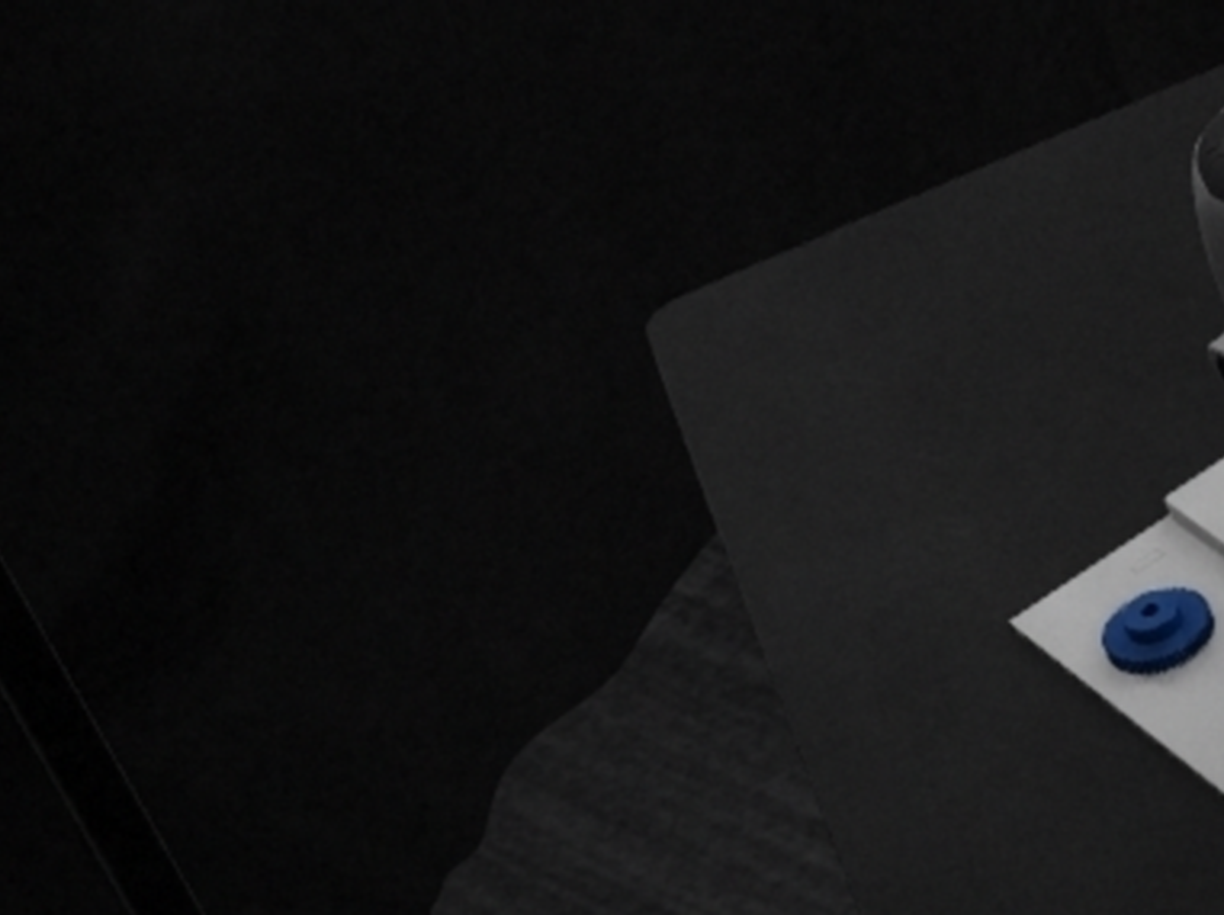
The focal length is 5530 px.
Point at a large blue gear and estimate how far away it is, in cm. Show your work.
Location: (1148, 650)
Opposite edges: (1105, 654), (1210, 609)
Size in the image = sqrt((1210 - 1105)^2 + (654 - 609)^2) = 114 px
Actual size: about 6.3 cm
Distance = focal length * actual size / size in the image = 5530 * 6.3 / 114 = 305.6 cm
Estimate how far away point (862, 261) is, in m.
3.441
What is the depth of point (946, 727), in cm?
306.8
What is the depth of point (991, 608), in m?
3.136
